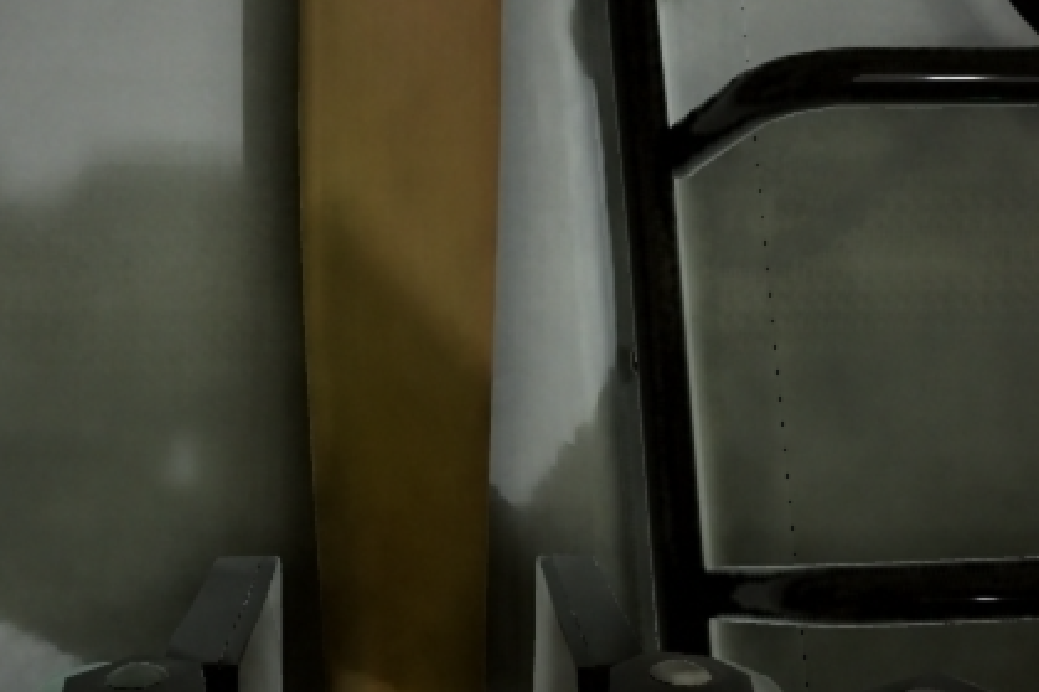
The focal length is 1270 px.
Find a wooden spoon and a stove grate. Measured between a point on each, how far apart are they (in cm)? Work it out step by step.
Wooden spoon: at (368, 90), depth: about 15.3 cm
Stove grate: at (888, 596), depth: about 13.4 cm
Difference across the image: about 8.0 cm
Depth difference = 15.3 - 13.4 = 1.9 cm
Distance = sqrt(difference across the image^2 + depth difference^2) = sqrt(8.0^2 + 1.9^2) = 8.2 cm
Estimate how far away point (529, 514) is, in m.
0.160
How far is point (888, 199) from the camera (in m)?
0.197
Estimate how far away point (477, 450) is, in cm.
14.8
